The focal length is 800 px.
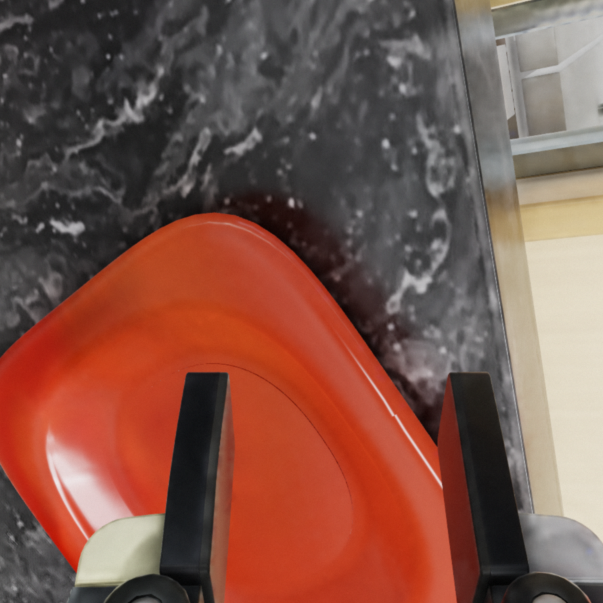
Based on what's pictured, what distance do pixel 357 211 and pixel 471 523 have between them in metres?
0.107

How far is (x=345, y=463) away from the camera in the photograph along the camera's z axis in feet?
0.761

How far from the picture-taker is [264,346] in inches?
8.72

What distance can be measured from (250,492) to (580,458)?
186 millimetres

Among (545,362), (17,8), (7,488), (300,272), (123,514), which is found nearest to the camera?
(300,272)

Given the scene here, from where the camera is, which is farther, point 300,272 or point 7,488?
point 7,488

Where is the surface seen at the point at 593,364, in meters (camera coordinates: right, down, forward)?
(0.129, 0.028, 0.349)

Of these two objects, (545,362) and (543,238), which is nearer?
(543,238)

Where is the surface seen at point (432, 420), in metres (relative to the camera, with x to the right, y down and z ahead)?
(0.036, 0.032, 0.217)

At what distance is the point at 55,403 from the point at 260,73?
12.7 centimetres

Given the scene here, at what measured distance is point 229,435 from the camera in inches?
5.33

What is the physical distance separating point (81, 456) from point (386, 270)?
0.130m

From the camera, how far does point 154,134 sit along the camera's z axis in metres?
0.222

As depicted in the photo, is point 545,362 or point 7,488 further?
point 545,362

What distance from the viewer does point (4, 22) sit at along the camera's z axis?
230 millimetres

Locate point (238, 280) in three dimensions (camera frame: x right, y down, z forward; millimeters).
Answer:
(-16, -5, 207)

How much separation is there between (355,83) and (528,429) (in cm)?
10.2

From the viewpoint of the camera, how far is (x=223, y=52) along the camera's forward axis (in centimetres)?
20.5

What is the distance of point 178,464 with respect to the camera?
0.389ft

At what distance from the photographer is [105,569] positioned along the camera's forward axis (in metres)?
0.110

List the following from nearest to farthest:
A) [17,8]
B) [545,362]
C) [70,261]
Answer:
[17,8] → [70,261] → [545,362]

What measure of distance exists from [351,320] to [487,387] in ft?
0.293

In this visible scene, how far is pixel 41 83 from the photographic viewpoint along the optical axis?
0.232 metres
